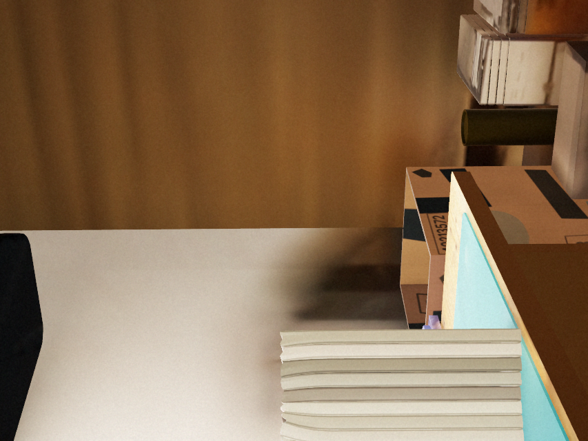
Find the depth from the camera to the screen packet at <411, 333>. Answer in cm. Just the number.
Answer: 52.6
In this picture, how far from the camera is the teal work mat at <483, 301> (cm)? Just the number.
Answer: 64.0
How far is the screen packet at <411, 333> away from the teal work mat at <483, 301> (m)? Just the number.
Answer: 0.139
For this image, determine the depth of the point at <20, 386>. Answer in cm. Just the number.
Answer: 8.7
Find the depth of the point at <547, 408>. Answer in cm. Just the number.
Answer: 46.5
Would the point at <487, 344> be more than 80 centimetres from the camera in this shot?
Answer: no
